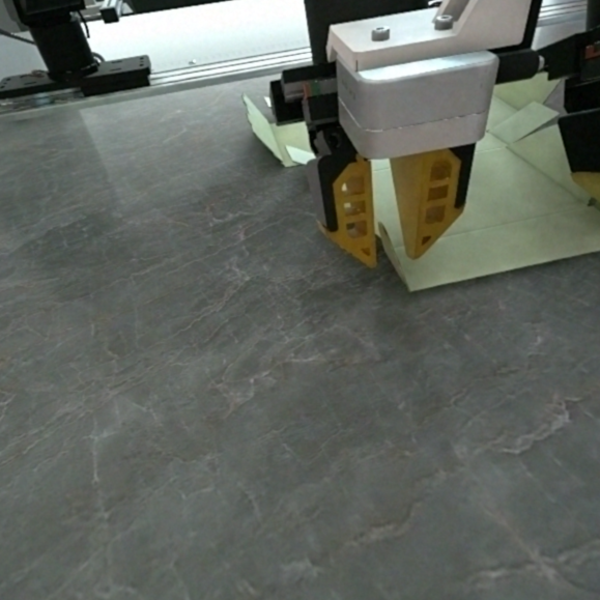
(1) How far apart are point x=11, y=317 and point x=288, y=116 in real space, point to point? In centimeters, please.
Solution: approximately 20.5 centimetres
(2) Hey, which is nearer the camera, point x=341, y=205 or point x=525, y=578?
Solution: point x=525, y=578
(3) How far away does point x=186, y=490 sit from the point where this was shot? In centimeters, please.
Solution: approximately 16.4 centimetres
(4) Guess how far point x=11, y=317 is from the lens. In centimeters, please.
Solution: approximately 25.1 centimetres
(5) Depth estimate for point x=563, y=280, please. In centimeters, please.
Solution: approximately 22.8 centimetres
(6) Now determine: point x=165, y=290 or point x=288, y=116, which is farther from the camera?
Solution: point x=165, y=290
